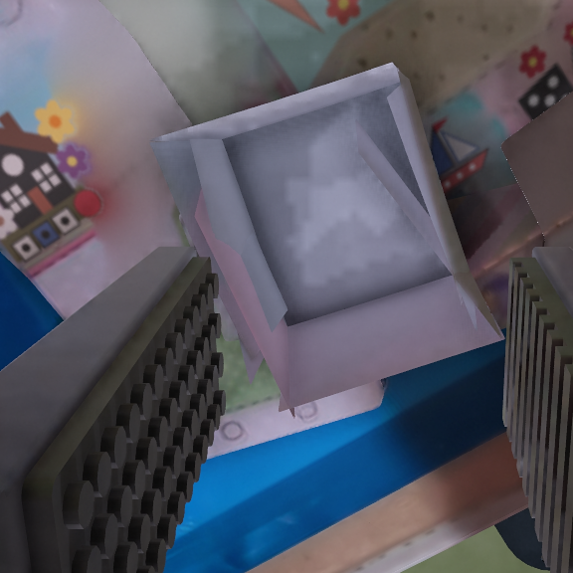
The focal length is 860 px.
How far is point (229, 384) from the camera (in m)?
0.228
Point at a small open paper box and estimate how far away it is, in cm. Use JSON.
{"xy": [340, 268], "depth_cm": 21.5}
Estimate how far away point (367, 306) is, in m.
0.213
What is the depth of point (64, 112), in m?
0.211
